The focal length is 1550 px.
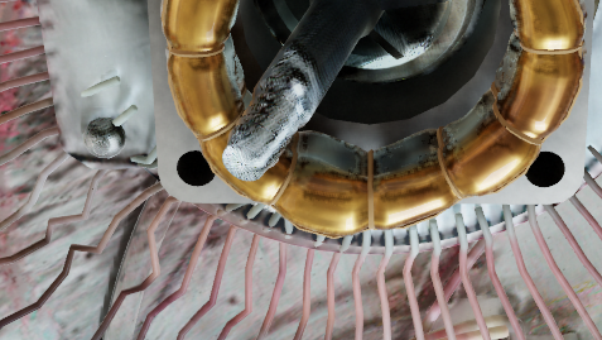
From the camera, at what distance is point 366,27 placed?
0.705ft

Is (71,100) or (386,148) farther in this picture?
(71,100)

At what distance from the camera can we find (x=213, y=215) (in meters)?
0.253

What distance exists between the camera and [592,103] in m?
0.238

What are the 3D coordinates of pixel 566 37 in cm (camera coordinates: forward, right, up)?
(19.4, 3.3, 1.7)

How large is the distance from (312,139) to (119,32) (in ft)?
0.133

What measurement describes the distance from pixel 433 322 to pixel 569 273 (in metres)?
0.043

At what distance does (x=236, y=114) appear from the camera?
0.669 ft

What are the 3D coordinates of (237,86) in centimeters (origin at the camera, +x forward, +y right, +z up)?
(20.5, -0.8, 1.1)

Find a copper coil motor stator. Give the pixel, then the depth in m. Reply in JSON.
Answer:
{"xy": [516, 115], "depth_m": 0.199}

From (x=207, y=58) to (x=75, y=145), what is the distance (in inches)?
2.13

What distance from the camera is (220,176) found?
206 mm

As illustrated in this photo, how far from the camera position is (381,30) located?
221 millimetres

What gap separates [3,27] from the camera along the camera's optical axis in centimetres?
24.2

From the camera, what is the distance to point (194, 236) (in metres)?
0.327

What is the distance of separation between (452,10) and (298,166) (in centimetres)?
3.3
